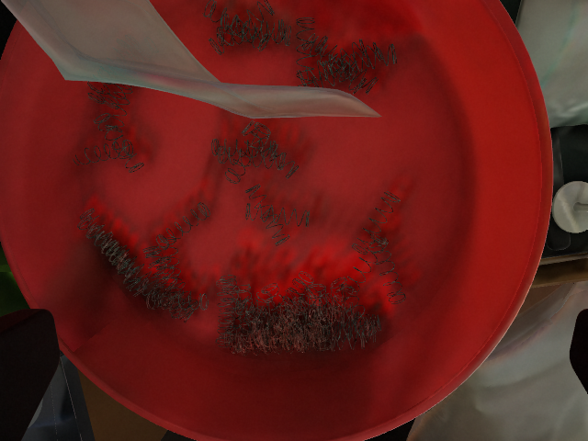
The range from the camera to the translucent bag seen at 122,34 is 12.2 cm.
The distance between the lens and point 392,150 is 19.6 cm.
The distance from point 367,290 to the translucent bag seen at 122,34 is 15.0 cm.
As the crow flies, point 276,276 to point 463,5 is 14.0 cm.
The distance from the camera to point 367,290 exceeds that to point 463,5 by 6.2 cm.
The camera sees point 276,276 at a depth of 21.9 cm.
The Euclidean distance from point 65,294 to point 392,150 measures 16.9 cm.
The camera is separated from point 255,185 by 21.1 cm.
